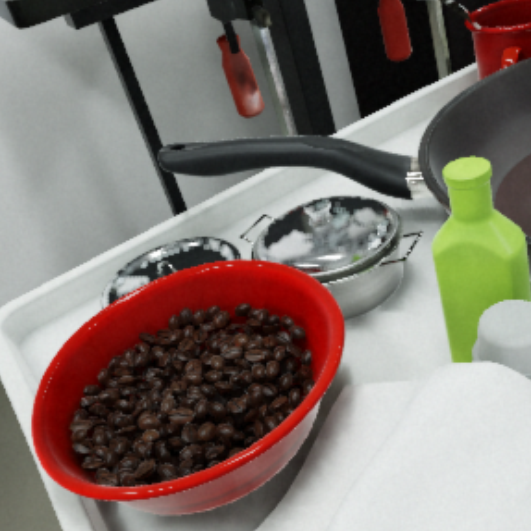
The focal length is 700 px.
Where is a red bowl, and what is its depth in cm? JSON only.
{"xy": [67, 391], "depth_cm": 37.1}
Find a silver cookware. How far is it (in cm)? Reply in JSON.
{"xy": [291, 235], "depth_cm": 43.6}
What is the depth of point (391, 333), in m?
0.41
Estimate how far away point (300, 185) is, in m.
0.59
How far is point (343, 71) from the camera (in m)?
2.16
